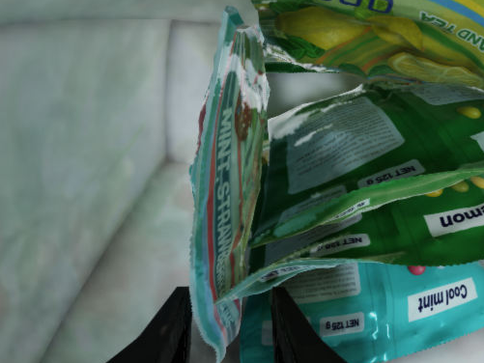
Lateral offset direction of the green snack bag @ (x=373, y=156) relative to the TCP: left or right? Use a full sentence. Relative to the end effector, the green snack bag @ (x=373, y=156) falls on the right.
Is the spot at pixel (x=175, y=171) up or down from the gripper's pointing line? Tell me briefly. Go down.
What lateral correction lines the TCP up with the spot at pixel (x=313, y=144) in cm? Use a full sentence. The off-center distance of the spot at pixel (x=313, y=144) from the gripper centerline is 3.1 cm to the right.
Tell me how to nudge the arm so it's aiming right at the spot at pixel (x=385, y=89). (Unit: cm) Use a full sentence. The planar move that aligns the end effector with the spot at pixel (x=385, y=89) is 7.3 cm to the right and 6.6 cm up.
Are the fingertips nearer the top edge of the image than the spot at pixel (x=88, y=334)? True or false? True.
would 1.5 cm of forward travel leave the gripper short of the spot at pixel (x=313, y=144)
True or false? true
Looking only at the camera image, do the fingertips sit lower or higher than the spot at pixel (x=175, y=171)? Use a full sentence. The fingertips are lower in the camera image.
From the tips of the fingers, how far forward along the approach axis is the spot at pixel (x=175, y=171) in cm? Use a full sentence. To be level with the spot at pixel (x=175, y=171), the gripper must still advance 13.1 cm.
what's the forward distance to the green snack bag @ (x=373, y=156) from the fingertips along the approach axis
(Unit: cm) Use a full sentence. Along the tool axis, the green snack bag @ (x=373, y=156) sits beyond the tool tip by 1.2 cm.
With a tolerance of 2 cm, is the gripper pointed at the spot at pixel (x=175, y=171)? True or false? false
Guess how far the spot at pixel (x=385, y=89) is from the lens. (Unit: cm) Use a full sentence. The z-distance from the camera to the spot at pixel (x=385, y=89) is 11.8 cm.
